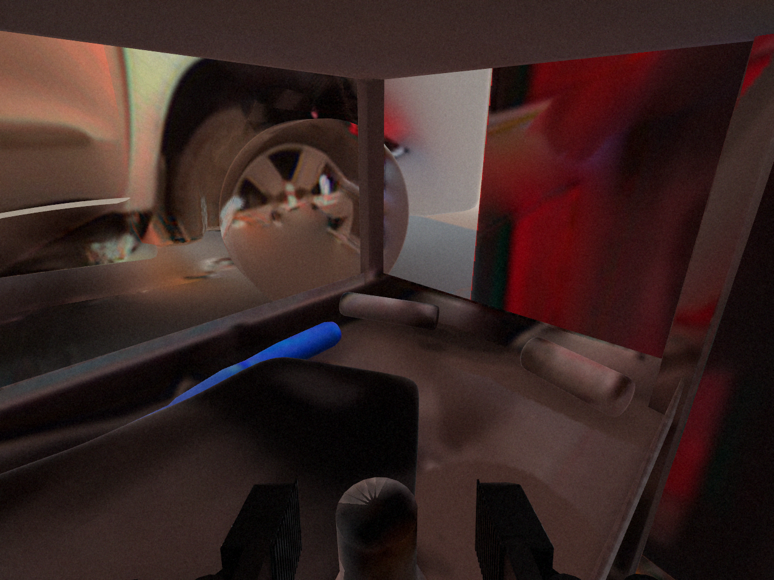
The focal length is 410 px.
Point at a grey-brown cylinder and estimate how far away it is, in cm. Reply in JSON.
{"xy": [352, 304], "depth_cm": 53.9}
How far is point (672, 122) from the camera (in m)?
0.391
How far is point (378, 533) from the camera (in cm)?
8.3
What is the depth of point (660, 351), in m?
0.443
